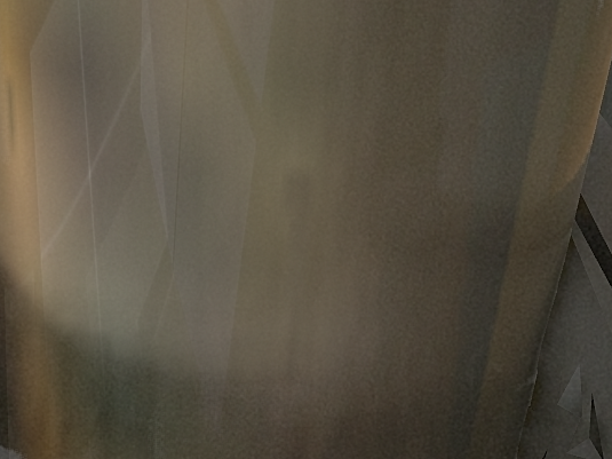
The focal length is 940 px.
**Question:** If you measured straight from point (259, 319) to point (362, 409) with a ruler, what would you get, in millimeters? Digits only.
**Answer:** 7

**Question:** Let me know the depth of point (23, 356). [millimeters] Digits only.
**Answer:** 46

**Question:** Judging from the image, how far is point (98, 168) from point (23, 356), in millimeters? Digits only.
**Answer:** 12

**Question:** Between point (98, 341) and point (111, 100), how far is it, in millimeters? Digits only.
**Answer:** 12

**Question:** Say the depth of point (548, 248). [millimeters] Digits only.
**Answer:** 47

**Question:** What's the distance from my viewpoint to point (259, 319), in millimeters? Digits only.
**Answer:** 41

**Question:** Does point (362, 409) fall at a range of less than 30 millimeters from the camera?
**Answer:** no

